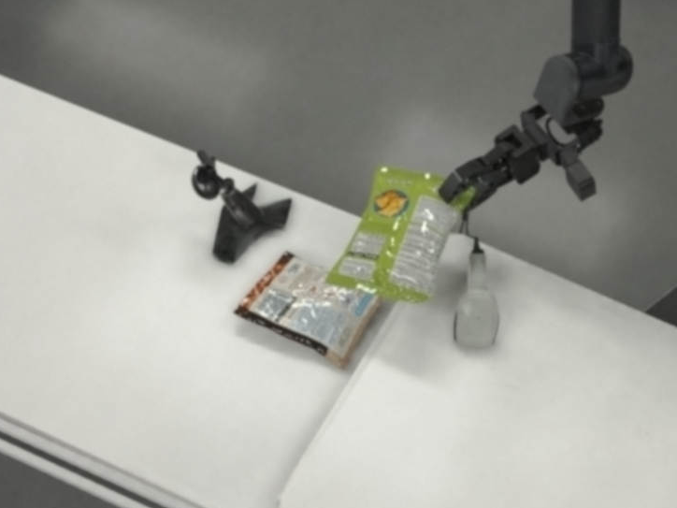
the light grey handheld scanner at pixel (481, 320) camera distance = 1.70 m
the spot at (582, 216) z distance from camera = 2.88 m
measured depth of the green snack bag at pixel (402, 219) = 1.71 m
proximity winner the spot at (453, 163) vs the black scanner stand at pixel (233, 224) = The black scanner stand at pixel (233, 224)
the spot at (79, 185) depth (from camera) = 1.97 m
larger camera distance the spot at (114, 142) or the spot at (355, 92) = The spot at (355, 92)
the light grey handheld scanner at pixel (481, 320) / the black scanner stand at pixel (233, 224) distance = 0.47 m
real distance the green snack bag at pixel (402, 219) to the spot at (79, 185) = 0.62 m
